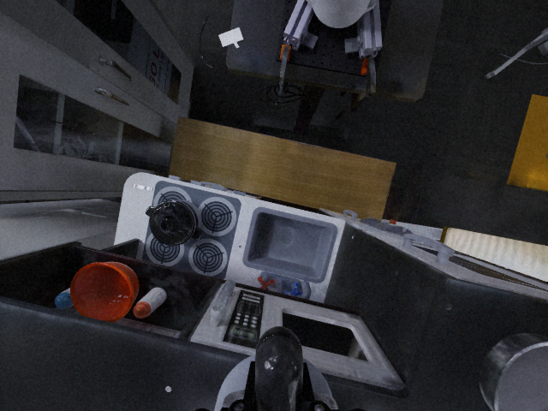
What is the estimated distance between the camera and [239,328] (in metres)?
0.286

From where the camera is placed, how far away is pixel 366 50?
1.816ft

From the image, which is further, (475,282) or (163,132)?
(163,132)

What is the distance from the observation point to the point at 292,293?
550 millimetres

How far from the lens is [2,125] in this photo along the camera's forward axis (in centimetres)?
51.4

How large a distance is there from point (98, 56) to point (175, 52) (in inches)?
22.15

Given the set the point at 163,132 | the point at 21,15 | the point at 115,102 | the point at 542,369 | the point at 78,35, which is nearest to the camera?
the point at 542,369

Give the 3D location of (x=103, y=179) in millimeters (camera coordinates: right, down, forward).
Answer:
(-702, -107, 832)

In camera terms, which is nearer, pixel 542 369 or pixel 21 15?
pixel 542 369

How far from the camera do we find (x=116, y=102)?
827 millimetres

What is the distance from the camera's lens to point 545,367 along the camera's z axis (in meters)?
0.229

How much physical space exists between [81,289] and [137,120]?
0.869m

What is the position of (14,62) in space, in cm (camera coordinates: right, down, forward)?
(-65.9, -36.1, 51.3)

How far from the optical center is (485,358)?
0.228m

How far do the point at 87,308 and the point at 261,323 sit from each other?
318 mm

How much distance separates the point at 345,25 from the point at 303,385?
2.416 feet

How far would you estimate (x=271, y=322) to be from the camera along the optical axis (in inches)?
12.45
